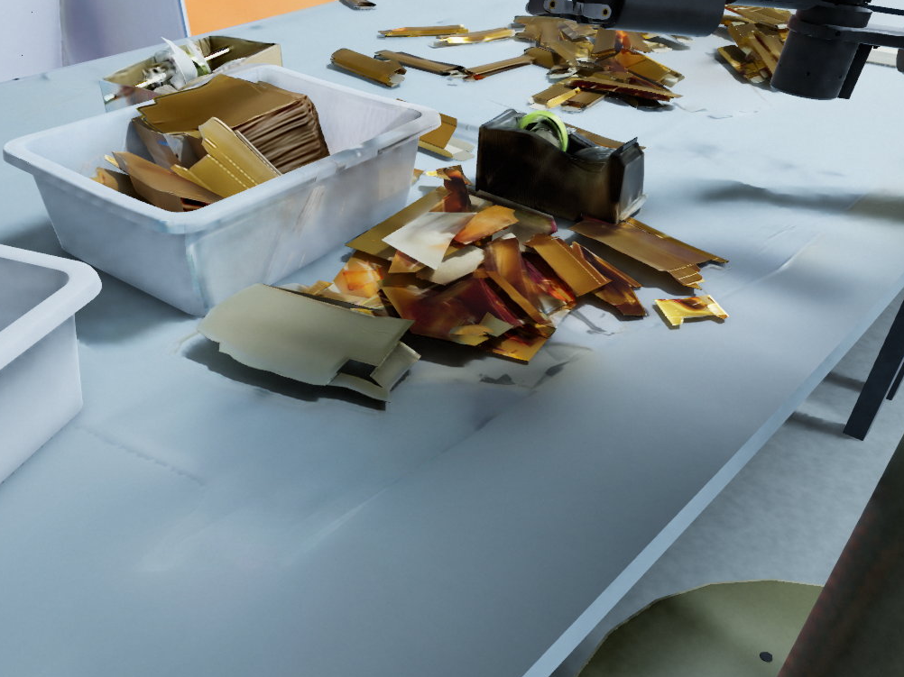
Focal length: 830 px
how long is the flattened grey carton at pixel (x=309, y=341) 15.4 cm
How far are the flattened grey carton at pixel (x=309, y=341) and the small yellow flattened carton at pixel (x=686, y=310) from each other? 29.3 cm
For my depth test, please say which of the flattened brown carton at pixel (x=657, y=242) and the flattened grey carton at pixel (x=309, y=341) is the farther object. the flattened brown carton
